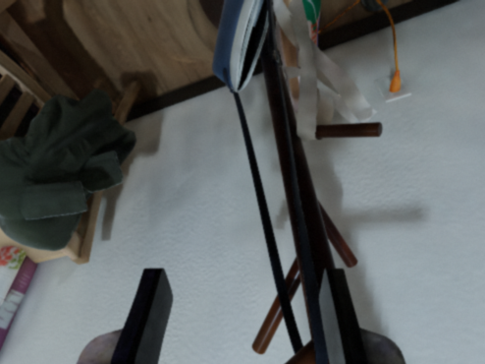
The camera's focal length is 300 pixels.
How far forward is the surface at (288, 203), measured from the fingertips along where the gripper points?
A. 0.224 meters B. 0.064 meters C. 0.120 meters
A. 0.224 meters
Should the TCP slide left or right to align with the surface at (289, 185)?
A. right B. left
A. right
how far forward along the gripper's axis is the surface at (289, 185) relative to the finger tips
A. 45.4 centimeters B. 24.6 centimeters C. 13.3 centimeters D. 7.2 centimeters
B. 24.6 centimeters
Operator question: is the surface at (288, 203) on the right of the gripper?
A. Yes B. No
A. Yes
